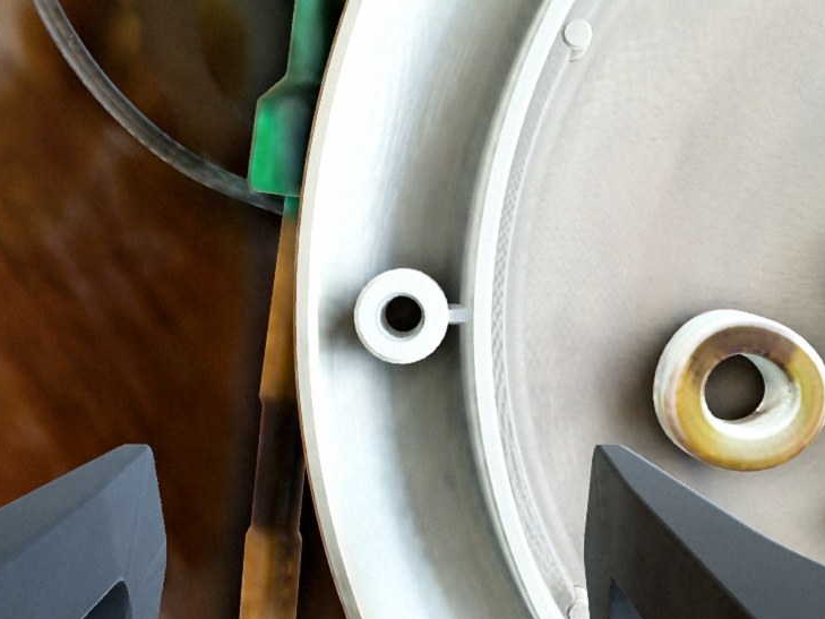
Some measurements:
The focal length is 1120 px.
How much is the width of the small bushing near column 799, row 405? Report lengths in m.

0.022m

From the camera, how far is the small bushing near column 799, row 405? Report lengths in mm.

144mm

